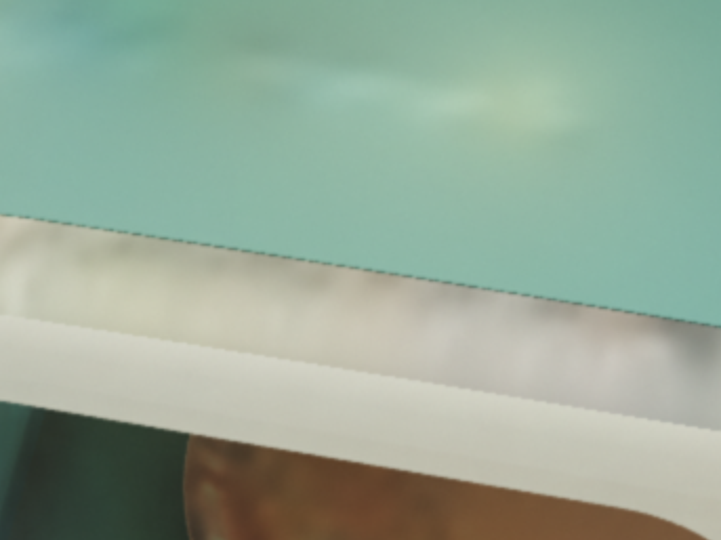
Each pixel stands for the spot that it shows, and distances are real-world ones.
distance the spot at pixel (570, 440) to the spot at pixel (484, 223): 25mm
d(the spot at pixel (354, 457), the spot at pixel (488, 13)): 50mm
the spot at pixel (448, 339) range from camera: 474mm
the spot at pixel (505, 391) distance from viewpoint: 473mm
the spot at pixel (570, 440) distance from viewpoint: 475mm
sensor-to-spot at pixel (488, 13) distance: 497mm
